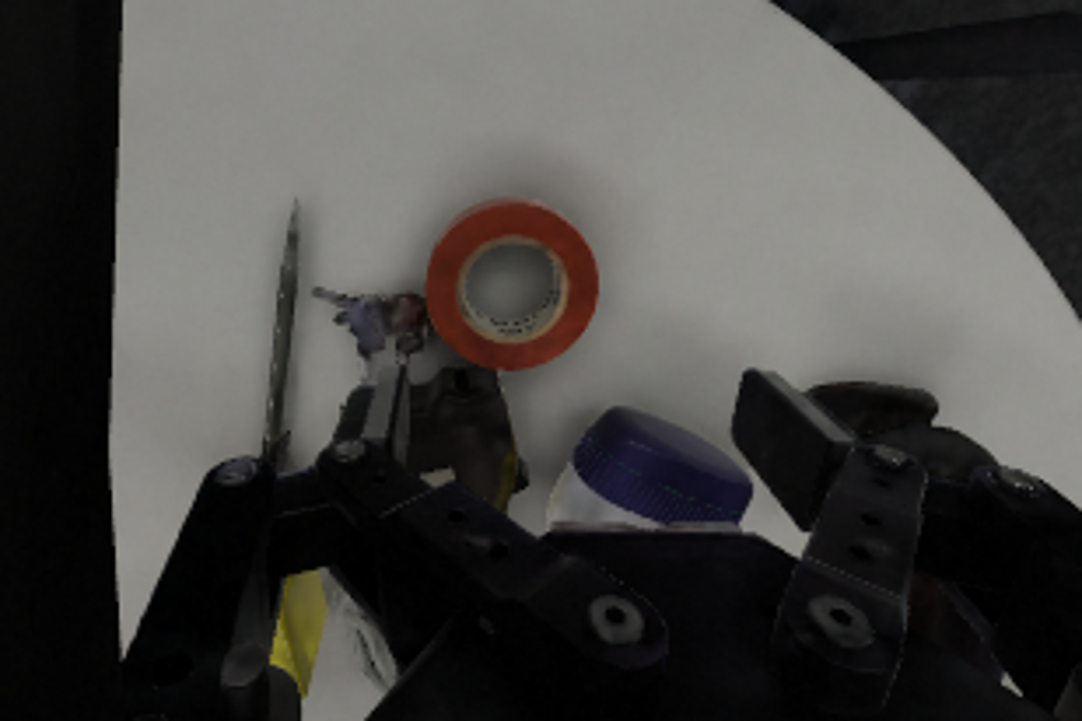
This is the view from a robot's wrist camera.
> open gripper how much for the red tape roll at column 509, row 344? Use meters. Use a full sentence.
The width of the red tape roll at column 509, row 344 is 0.065 meters.
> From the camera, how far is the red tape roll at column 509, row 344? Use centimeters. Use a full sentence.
From the lens, the red tape roll at column 509, row 344 is about 23.3 centimeters away.
